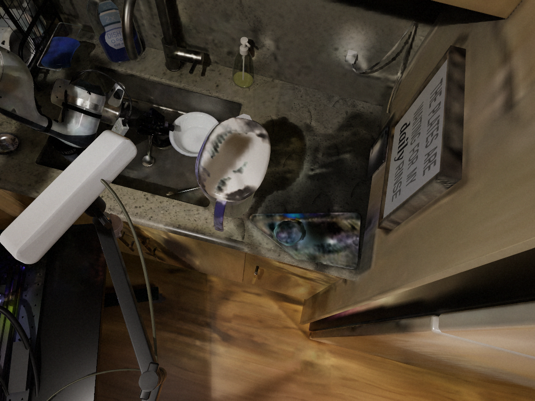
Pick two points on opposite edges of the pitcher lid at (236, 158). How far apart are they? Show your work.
Actual size ≈ 15.0 cm
Edges: (203, 147), (267, 168)
Size in the image = √((267 - 203)² + (168 - 147)²) = 67 px
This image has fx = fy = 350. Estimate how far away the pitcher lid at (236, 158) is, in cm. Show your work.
Distance = focal length · actual size / size in the image = 350 · 15.0 / 67 = 78.4 cm
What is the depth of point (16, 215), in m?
1.46
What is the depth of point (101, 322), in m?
0.88
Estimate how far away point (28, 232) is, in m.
0.37
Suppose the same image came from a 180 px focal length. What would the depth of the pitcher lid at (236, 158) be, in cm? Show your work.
Distance = focal length · actual size / size in the image = 180 · 15.0 / 67 = 40.3 cm
